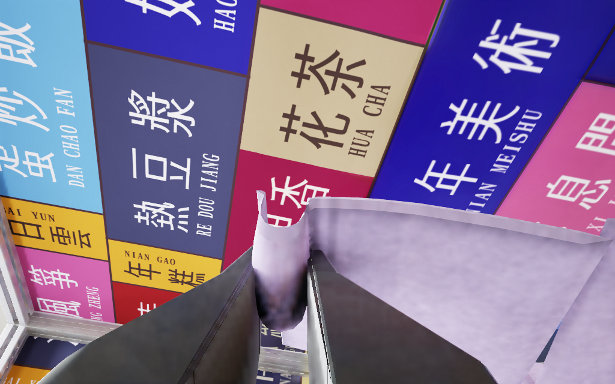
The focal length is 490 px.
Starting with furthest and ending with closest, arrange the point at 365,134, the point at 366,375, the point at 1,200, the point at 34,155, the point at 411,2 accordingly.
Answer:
the point at 1,200
the point at 34,155
the point at 365,134
the point at 411,2
the point at 366,375

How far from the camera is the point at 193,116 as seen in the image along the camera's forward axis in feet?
1.773

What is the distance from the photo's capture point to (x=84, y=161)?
0.593 meters

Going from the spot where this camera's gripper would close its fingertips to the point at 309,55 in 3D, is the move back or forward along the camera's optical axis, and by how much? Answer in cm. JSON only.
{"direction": "forward", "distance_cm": 34.7}

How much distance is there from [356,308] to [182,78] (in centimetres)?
46.9

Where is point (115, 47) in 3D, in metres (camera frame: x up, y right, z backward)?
(0.145, -0.193, -0.491)

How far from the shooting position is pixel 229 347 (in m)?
0.087

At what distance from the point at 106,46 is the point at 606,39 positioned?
49.0 cm

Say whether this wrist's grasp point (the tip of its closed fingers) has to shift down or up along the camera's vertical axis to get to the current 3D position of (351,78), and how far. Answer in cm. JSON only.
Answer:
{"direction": "up", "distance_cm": 14.3}

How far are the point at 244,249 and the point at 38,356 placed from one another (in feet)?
1.365

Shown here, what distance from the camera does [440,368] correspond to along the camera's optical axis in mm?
63

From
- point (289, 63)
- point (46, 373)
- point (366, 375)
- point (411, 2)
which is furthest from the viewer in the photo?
point (46, 373)

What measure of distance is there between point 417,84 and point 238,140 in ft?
0.675

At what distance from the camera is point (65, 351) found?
0.812 metres

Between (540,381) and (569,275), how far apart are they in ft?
0.163

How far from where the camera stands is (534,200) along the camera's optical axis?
611 mm

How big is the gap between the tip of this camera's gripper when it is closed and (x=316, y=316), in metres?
0.050

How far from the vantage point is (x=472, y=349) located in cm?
14.6

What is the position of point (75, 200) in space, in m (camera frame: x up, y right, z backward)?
(-0.011, -0.304, -0.639)

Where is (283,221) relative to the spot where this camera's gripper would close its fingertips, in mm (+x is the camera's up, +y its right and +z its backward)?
(-11, -26, -503)

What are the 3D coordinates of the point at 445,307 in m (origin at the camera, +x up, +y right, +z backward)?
(-0.032, 0.039, -0.136)

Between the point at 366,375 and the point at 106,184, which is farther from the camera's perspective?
the point at 106,184

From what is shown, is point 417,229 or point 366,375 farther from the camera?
point 417,229

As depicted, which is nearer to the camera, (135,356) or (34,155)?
(135,356)

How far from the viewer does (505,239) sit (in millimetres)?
114

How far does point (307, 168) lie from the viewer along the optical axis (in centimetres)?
57.7

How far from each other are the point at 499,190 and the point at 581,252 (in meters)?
0.519
